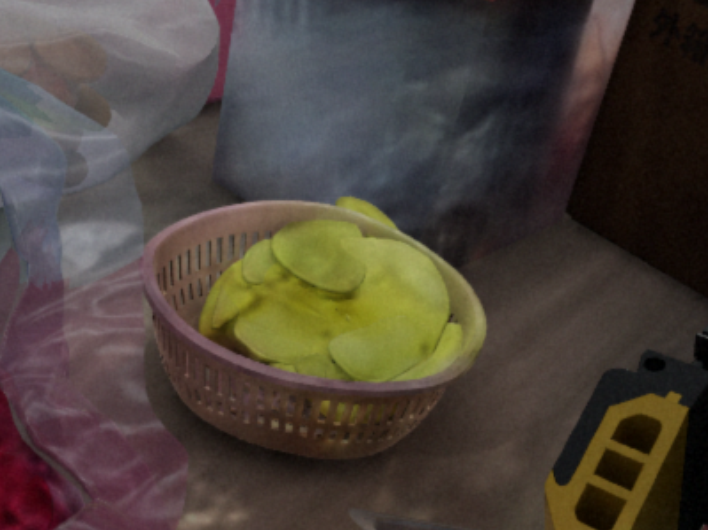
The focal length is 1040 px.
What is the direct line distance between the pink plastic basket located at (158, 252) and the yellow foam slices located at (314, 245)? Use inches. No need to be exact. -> 4 in
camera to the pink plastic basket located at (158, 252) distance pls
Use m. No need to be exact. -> 0.64 m
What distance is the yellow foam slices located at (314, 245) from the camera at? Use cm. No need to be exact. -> 69 cm
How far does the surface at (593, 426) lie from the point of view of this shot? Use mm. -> 270 mm
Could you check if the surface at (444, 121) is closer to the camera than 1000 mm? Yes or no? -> yes
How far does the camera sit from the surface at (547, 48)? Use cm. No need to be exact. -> 78 cm
